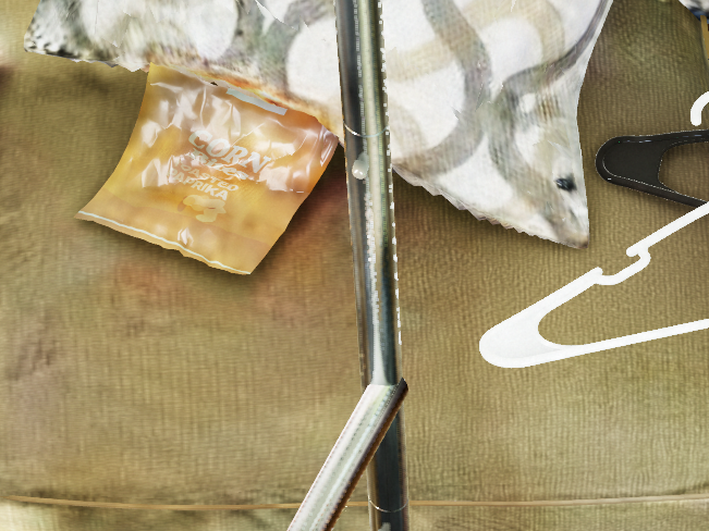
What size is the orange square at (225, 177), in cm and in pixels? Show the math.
Real size ≈ 13.2 cm
Opposite edges: (128, 143), (300, 204)
Size in pixels = √((300 − 128)² + (204 − 143)²) = 182 px
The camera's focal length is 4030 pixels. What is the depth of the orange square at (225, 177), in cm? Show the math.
Depth = focal length × real size ÷ size in pixels = 4030 × 13.2 ÷ 182 = 292.3 cm
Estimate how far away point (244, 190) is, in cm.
280.4
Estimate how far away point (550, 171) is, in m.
2.77
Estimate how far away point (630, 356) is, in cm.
274.0
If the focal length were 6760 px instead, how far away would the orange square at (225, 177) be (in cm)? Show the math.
Depth = focal length × real size ÷ size in pixels = 6760 × 13.2 ÷ 182 = 490.3 cm
